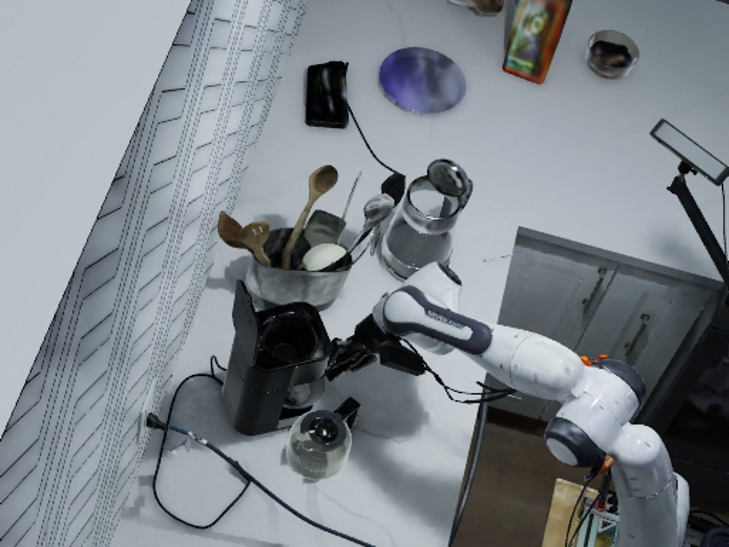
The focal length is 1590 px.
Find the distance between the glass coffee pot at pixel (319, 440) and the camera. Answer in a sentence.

I'd estimate 10.4 ft.

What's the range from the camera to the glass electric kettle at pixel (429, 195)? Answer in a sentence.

It's about 11.5 ft away.

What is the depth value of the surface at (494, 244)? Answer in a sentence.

Its depth is about 12.0 ft.

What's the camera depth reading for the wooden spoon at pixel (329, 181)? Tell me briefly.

Close to 11.0 ft.

